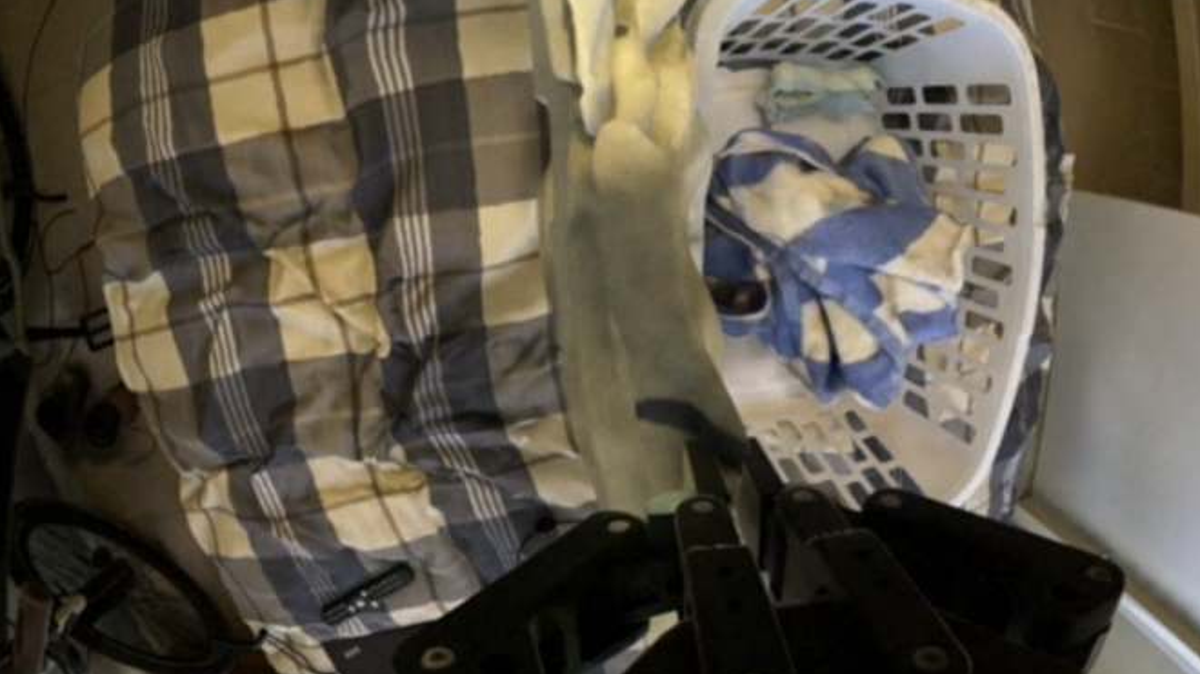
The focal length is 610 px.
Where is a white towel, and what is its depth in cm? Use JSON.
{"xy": [606, 51], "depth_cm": 16.6}
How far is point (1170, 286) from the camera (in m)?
0.870
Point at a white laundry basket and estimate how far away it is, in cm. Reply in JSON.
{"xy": [904, 429], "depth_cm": 73.4}
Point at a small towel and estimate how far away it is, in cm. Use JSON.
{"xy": [808, 97], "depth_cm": 62.4}
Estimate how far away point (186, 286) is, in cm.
61.5
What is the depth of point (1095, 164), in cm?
113.2
